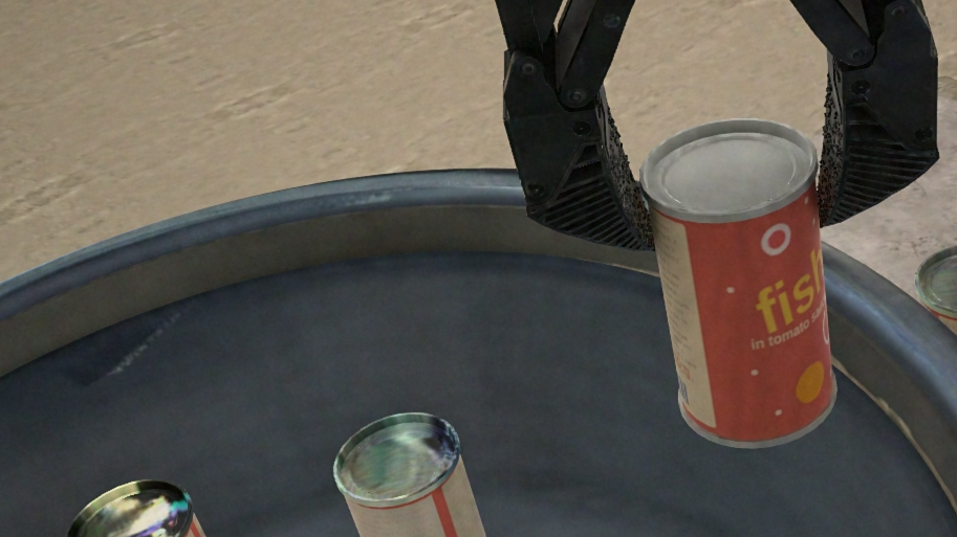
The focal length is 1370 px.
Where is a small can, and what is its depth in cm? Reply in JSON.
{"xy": [749, 330], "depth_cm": 39.5}
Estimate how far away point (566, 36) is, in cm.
34.7
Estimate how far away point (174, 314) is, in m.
0.61
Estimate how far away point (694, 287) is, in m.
0.39
